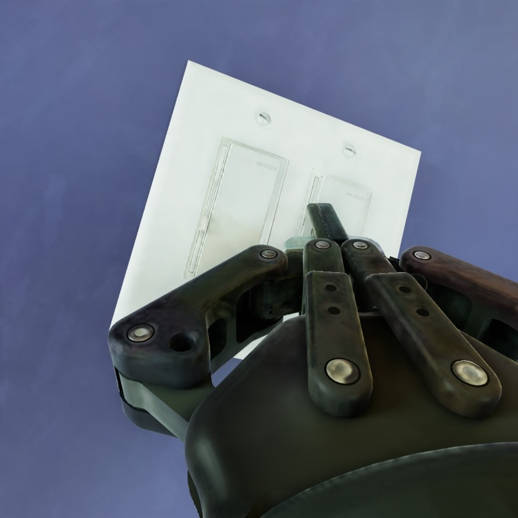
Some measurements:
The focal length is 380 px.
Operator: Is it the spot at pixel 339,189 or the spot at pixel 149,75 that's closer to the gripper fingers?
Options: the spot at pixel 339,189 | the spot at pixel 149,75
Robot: the spot at pixel 339,189
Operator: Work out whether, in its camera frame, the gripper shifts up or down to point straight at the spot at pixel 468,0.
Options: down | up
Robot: up
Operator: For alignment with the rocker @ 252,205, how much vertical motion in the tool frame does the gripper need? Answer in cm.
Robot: up: 0.5 cm
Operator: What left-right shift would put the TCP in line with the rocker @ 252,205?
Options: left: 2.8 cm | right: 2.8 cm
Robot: left: 2.8 cm
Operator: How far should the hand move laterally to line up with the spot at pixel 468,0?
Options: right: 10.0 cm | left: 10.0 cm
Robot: right: 10.0 cm
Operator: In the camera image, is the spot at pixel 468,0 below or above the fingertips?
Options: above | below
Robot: above
